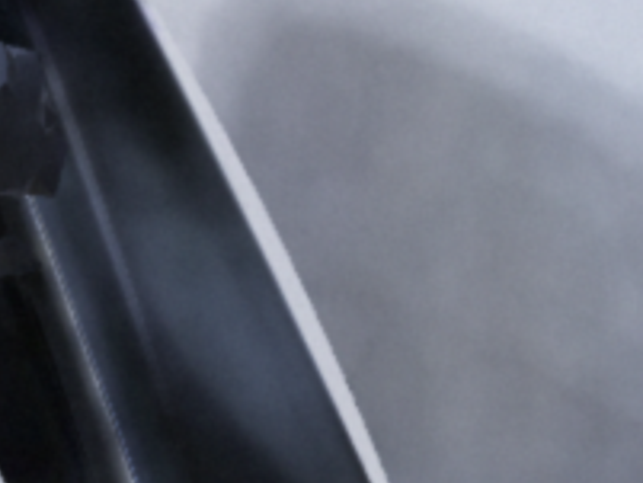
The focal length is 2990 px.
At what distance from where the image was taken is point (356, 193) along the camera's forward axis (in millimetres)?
770

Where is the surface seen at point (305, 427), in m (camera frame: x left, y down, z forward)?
(0.002, 0.022, 0.357)

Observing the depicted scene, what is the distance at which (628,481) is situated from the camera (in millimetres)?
744

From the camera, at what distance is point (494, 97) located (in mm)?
726

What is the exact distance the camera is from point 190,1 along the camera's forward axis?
0.784 meters

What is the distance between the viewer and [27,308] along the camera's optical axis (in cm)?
74.7

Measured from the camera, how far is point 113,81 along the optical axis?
1.289 ft

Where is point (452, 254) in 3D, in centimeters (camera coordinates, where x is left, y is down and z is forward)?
(-3.3, 0.3, 75.5)

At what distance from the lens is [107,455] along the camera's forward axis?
72.7cm

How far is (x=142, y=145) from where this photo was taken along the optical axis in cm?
38.4

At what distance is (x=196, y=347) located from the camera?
362 millimetres
